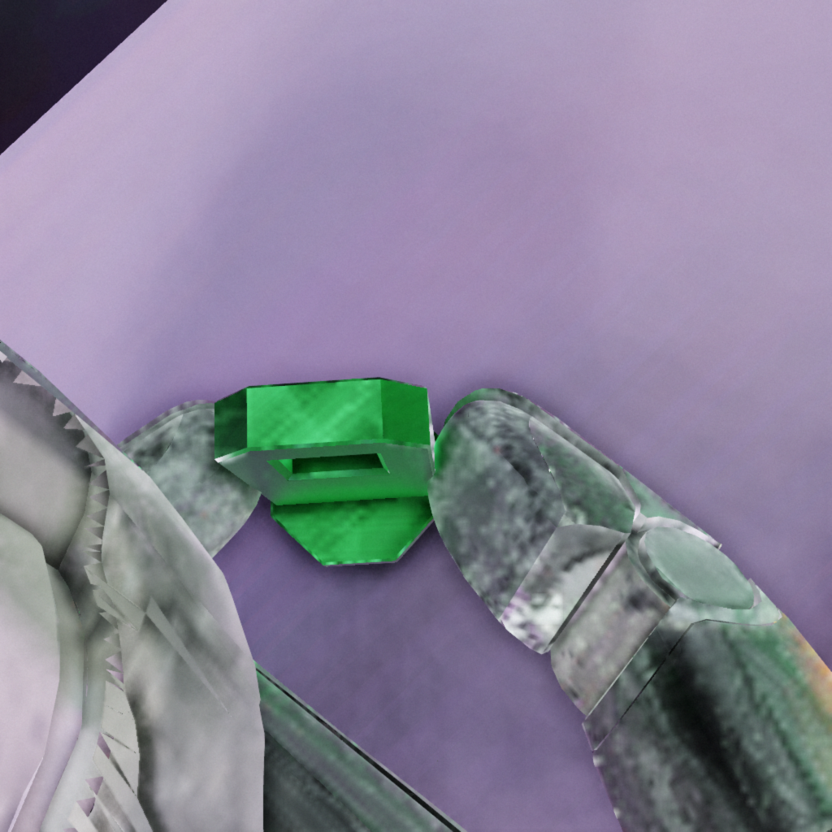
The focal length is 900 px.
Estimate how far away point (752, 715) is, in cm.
6.8
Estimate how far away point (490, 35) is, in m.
0.14
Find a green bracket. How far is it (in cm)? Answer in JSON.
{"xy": [339, 506], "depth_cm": 10.9}
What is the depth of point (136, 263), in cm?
13.6
